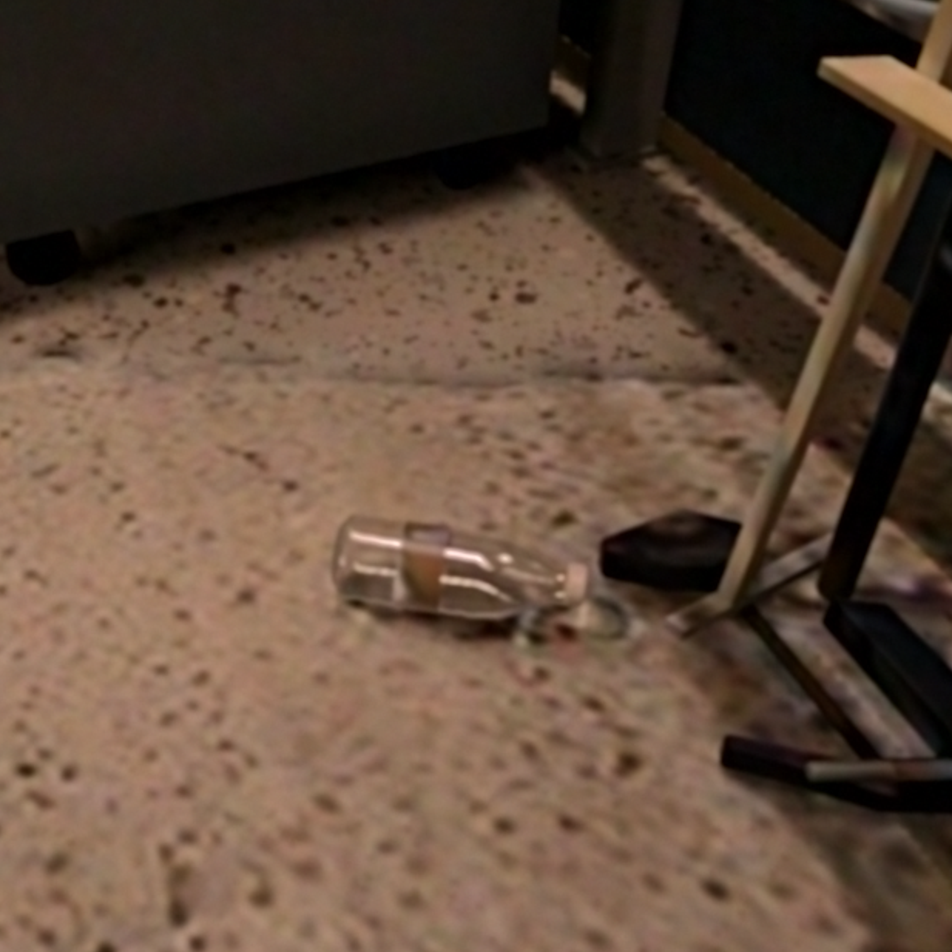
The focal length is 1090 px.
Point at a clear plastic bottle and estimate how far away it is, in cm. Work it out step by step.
Position in the image: (452, 580)
Endpoints: (331, 553), (584, 589)
Apparent size = sqrt((584 - 331)**2 + (589 - 553)**2) = 256 px
Physical size ~ 16.7 cm
Depth = focal length * physical size / apparent size = 1090 * 16.7 / 256 = 71.1 cm
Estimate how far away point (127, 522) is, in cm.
79.3
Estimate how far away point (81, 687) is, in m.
0.692
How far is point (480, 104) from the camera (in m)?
1.007
